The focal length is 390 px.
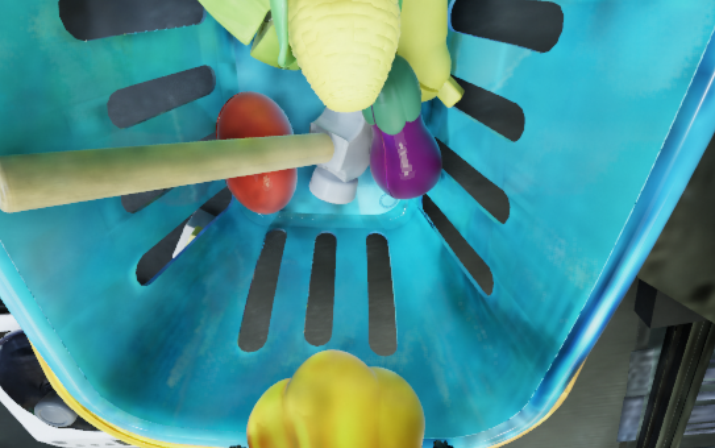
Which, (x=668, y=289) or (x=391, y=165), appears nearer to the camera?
(x=391, y=165)

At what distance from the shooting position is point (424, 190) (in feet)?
0.639

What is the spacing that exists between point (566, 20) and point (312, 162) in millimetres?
108

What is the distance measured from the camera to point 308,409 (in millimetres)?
98

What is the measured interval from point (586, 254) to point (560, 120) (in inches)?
1.63

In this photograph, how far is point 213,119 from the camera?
20.0 cm

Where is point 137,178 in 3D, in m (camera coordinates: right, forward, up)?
(-0.068, 0.116, 0.014)

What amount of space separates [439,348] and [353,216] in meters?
0.098

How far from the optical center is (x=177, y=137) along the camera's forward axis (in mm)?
174

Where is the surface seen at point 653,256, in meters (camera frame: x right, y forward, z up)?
(0.164, 0.225, -0.018)

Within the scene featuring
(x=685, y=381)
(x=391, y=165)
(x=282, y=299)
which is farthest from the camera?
(x=685, y=381)

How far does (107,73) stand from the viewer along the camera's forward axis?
133 mm

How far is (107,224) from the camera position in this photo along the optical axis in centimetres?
14.0

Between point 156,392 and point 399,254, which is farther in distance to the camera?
point 399,254

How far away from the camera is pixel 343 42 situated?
11.8 centimetres

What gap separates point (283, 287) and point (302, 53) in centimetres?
12.5

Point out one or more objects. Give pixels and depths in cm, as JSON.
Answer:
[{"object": "wooden handle", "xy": [337, 145], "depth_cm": 18.6}, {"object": "purple vegetable", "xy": [412, 145], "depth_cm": 17.4}]

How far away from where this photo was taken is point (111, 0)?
7.29 inches
